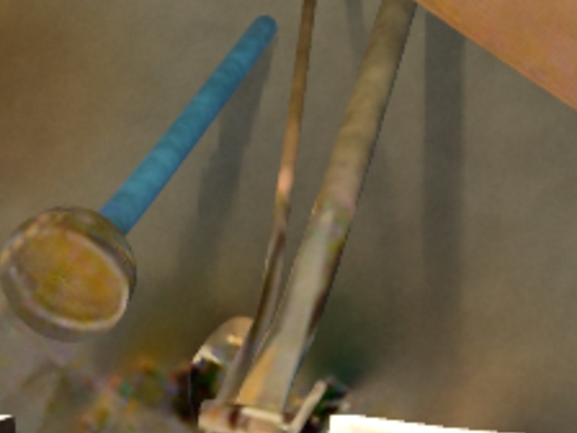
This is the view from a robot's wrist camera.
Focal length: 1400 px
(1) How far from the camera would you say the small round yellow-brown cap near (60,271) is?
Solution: It's 95.2 cm away.
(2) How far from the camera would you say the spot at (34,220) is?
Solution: It's 94.4 cm away.
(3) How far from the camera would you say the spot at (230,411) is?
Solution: It's 76.8 cm away.
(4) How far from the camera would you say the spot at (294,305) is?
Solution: It's 86.5 cm away.
